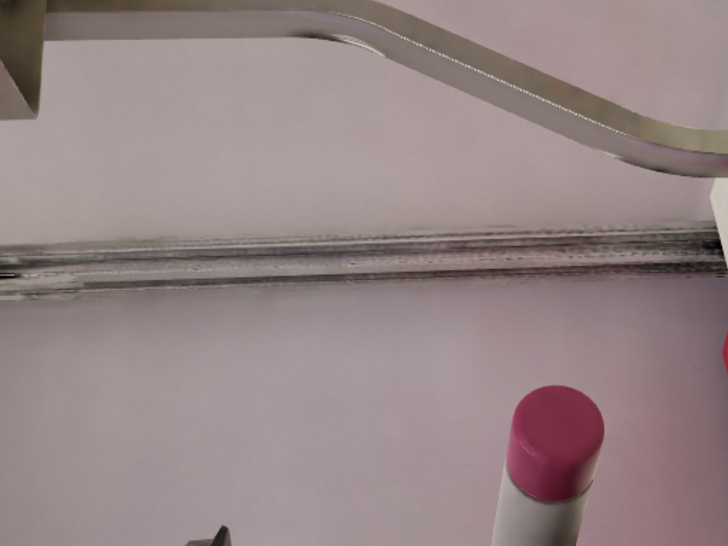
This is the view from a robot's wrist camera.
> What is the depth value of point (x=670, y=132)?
41.8 centimeters.
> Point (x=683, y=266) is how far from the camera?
About 91.0 centimeters from the camera.
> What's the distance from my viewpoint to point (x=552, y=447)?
12.4 centimeters.
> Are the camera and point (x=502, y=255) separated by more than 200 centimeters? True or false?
false
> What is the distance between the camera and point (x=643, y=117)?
Depth: 42.0 centimeters.
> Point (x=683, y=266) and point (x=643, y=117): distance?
Approximately 51.1 centimeters.
